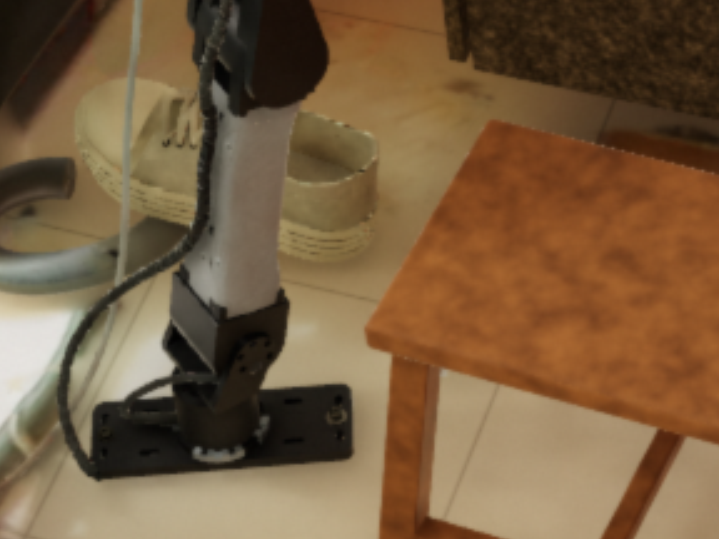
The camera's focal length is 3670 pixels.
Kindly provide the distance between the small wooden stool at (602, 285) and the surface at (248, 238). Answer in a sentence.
It comes to 0.28 m.
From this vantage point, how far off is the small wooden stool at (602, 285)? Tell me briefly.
Maybe 2.51 m.
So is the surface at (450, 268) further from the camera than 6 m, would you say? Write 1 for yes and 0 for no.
0
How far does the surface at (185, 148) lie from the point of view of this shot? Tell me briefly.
2.86 m, roughly.
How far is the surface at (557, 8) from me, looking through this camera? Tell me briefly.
Approximately 2.95 m.
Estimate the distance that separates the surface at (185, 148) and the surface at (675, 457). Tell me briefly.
About 0.47 m, straight-line.
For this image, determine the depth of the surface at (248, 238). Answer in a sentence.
The camera is 2.63 m from the surface at (248, 238).
